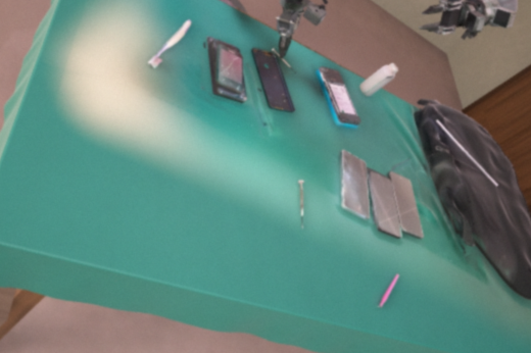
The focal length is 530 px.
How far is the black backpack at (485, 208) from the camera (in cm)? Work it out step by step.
True size ≈ 56.1 cm
Endpoints: (448, 106), (516, 293)
Size in the image = √((516 − 448)² + (293 − 106)²) = 199 px
Distance from the camera = focal length × true size / size in the image = 530 × 56.1 / 199 = 149.4 cm
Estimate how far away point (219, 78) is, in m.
1.07
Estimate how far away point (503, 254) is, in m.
1.34
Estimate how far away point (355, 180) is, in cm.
118.8
